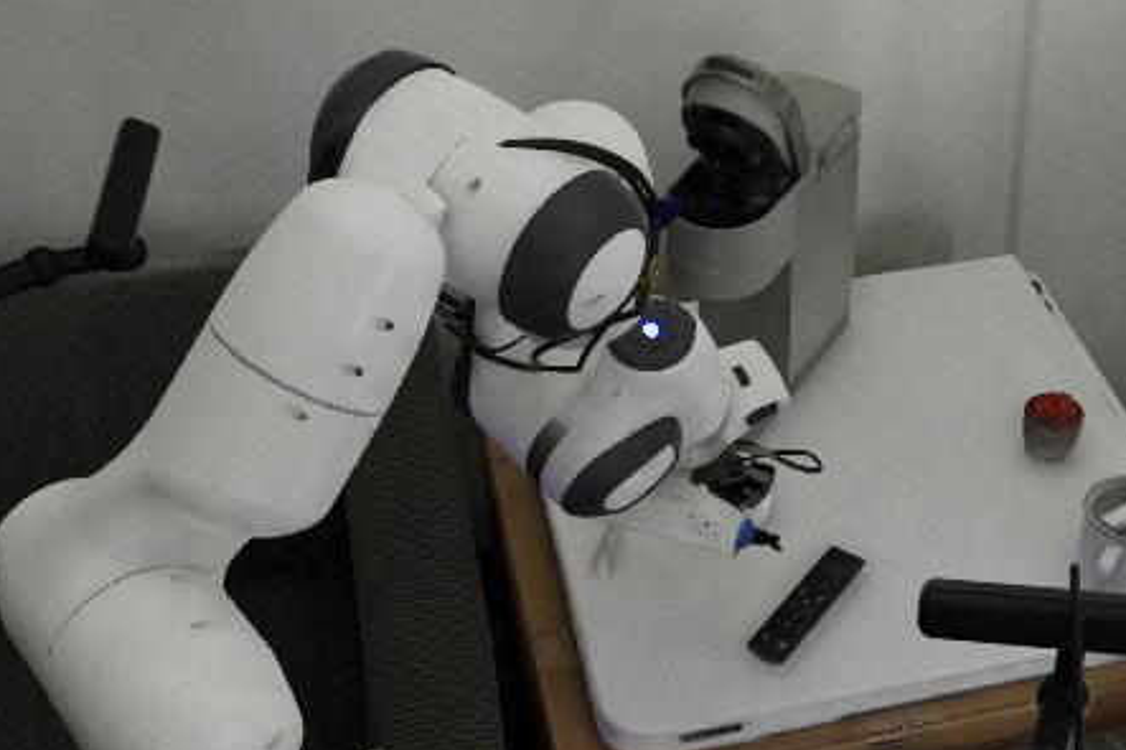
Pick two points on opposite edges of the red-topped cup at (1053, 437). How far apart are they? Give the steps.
True size ~ 7.8 cm
Edges: (1053, 391), (1053, 467)
Size in the image = 467 - 391 = 76 px
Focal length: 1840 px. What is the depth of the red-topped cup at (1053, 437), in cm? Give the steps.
Distance from the camera = focal length * true size / size in the image = 1840 * 7.8 / 76 = 188.8 cm
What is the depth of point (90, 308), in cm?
194.3
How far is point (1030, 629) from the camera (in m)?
1.02
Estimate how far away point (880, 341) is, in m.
2.04
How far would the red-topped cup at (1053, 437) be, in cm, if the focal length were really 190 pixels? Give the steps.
Distance from the camera = focal length * true size / size in the image = 190 * 7.8 / 76 = 19.5 cm
